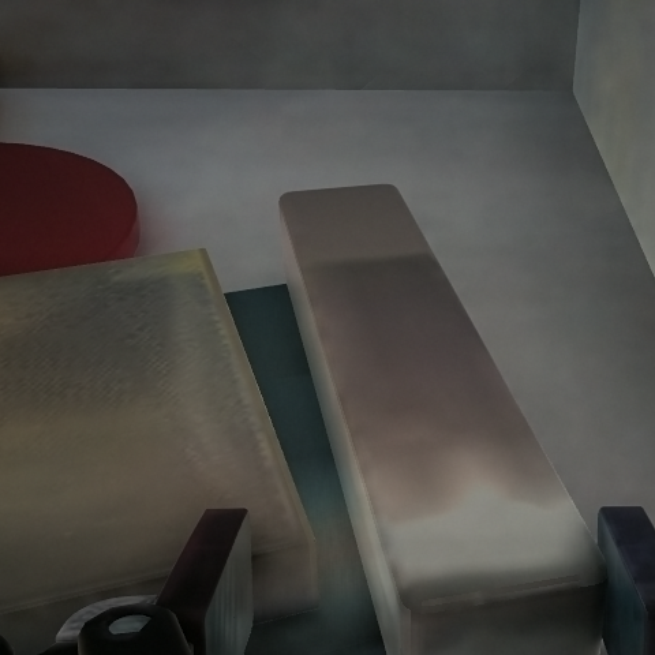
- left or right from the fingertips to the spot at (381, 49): Left
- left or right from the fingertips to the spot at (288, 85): Left
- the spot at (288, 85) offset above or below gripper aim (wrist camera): Up by 86 millimetres
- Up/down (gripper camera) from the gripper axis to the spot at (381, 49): Up
